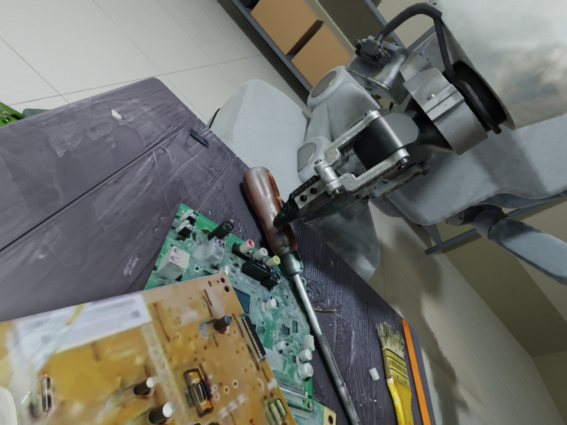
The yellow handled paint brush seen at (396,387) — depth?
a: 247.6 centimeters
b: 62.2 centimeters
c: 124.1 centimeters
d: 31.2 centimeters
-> d
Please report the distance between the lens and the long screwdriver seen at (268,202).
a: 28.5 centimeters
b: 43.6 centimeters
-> a
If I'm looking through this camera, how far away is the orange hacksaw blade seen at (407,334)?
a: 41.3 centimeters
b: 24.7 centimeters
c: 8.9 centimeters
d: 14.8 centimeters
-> a
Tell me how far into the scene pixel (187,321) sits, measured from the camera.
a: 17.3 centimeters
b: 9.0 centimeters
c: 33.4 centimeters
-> a
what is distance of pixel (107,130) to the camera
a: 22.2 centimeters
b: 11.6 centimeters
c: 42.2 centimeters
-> a
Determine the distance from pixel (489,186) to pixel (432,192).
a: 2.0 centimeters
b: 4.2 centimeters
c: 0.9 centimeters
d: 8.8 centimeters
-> d
